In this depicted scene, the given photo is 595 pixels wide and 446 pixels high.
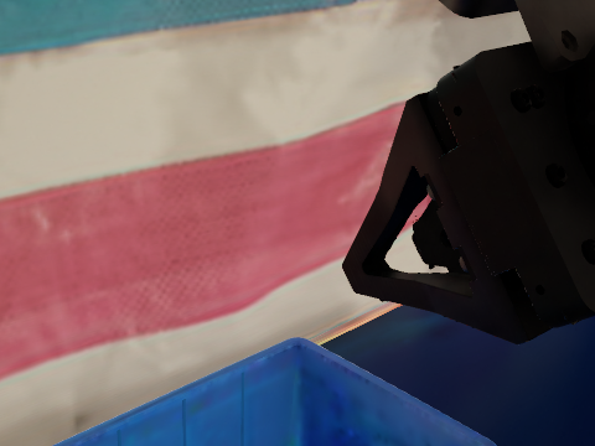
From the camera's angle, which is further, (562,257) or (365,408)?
(365,408)

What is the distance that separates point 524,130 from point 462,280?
64mm

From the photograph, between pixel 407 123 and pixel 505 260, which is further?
pixel 407 123

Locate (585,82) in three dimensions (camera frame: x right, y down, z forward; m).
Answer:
(0.068, -0.033, 0.228)

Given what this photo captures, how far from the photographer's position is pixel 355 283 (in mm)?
305

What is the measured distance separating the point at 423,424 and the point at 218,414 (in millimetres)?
75

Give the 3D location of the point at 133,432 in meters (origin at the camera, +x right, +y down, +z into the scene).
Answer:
(-0.056, 0.071, 0.322)

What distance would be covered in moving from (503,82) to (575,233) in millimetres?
38

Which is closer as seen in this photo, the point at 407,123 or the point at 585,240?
the point at 585,240

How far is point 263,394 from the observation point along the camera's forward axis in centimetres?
36.3

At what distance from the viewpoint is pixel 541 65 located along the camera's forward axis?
232 millimetres

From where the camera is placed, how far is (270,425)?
37.2cm

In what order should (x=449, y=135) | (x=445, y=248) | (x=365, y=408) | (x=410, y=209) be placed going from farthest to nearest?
(x=365, y=408) → (x=445, y=248) → (x=410, y=209) → (x=449, y=135)

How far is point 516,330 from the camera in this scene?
0.779 feet

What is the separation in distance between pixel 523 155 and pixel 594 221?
0.080ft

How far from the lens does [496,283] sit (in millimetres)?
239

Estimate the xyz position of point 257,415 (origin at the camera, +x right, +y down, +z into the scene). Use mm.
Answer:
(-15, 74, 365)

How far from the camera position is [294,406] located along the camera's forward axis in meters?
0.38

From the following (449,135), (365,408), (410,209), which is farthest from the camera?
(365,408)

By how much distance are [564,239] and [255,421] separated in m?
0.18

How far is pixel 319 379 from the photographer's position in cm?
36.3

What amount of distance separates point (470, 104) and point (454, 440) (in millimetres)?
143

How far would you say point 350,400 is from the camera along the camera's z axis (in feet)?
1.16
